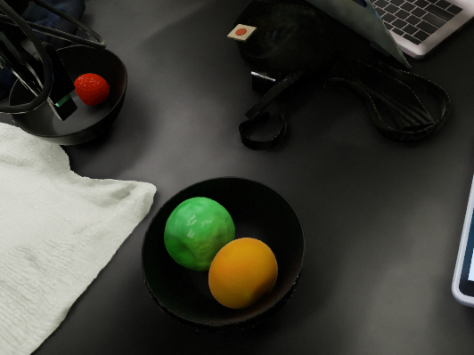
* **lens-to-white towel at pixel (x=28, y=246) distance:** 26.0 inches
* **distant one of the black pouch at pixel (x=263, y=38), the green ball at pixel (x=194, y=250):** the black pouch
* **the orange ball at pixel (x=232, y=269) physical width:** 2.7 inches
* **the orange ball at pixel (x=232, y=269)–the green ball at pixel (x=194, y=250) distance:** 2.1 inches
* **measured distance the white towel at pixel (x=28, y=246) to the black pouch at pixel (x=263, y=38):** 17.8 inches
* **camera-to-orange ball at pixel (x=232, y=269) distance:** 19.8 inches
